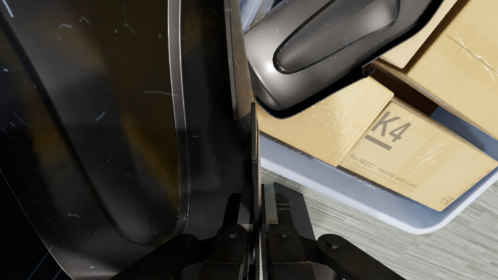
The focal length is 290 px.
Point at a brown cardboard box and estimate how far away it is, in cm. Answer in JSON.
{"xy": [393, 145], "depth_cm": 52.2}
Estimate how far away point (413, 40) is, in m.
0.429
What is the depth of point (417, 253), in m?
1.448
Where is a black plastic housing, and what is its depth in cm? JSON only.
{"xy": [291, 44], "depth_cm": 41.9}
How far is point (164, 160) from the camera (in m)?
0.157
